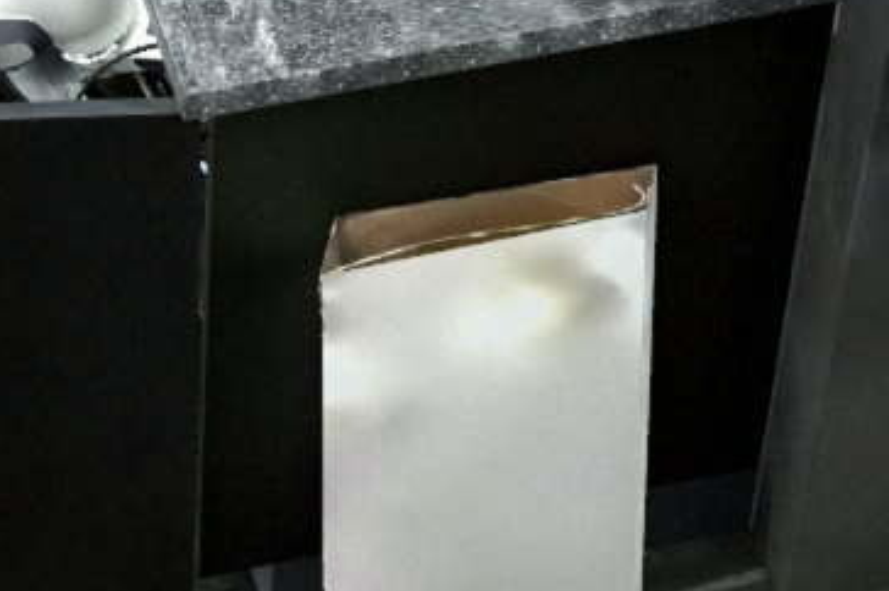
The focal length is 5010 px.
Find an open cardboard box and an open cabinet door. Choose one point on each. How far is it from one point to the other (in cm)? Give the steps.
Open cardboard box: pixel (543, 448), depth: about 470.5 cm
Open cabinet door: pixel (59, 384), depth: about 467.8 cm
Difference in the image plane: about 45.8 cm
Depth difference = 470.5 - 467.8 = 2.7 cm
Straight-line distance = sqrt(difference in the image plane^2 + depth difference^2) = sqrt(45.8^2 + 2.7^2) = 45.9 cm
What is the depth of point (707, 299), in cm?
480.0
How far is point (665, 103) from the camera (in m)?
4.56
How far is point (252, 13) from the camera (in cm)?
442.4
